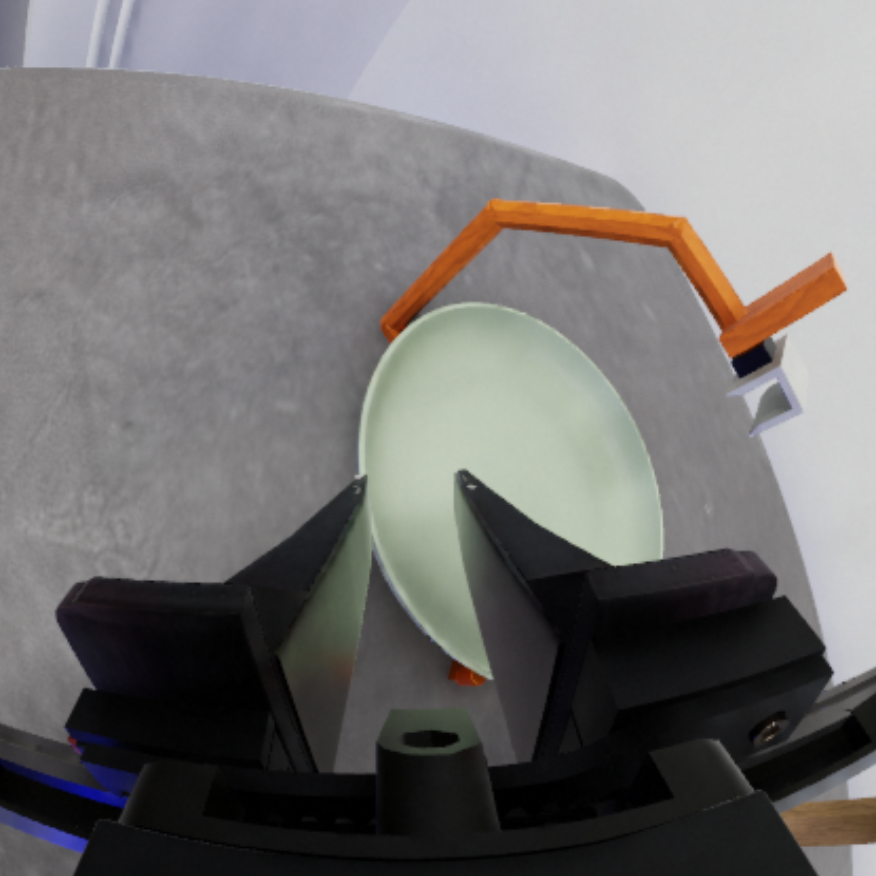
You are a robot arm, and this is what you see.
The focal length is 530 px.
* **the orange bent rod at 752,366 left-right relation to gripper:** right
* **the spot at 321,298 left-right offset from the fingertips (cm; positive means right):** -4
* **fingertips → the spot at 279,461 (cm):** 10
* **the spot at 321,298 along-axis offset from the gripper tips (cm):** 15
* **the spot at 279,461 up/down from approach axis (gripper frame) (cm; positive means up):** -3
